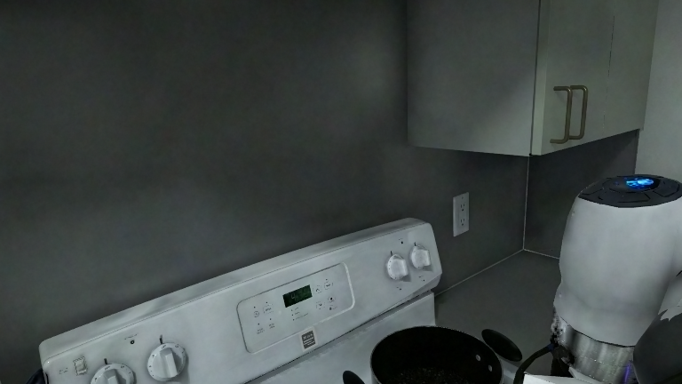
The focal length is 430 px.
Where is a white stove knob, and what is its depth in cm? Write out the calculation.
Position in the image: (170, 362)
Opposite edges: (153, 348), (179, 374)
Size in the image = √((179 - 153)² + (374 - 348)²) = 37 px
Actual size ≈ 5.4 cm
Distance from the camera = focal length · actual size / size in the image = 430 · 5.4 / 37 = 62.8 cm
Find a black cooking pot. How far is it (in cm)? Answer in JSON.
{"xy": [415, 350], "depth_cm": 86.0}
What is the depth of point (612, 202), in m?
0.33
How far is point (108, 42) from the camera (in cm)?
60.7
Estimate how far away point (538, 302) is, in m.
1.14
